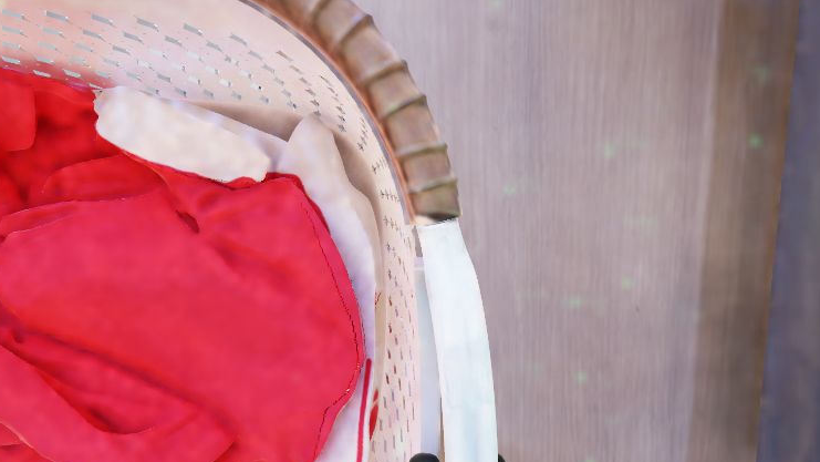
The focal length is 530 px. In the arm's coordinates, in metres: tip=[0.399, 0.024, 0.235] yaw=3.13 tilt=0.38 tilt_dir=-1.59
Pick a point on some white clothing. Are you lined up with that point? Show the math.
White clothing: pixel (156, 122)
Going straight down, the gripper lands at: (416, 274)
Offset right in the image ≈ -0.098 m
Offset up in the image ≈ 0.073 m
Image right, in the arm's axes = (cos(yaw), sin(yaw)) = (cos(3.13), sin(3.13)) = (-1.000, 0.012)
Image up, in the arm's axes = (-sin(yaw), cos(yaw)) = (-0.012, -1.000)
Move = offset right × image right + offset up × image up = -0.098 × (-1.000, 0.012) + 0.073 × (-0.012, -1.000) = (0.097, -0.074) m
New position = tip + move = (0.399, 0.024) + (0.097, -0.074) = (0.496, -0.050) m
Length of the move = √(0.097² + (-0.074)²) = 0.122 m
Lined up (within 0.02 m)? 0.122 ≥ 0.02, so no
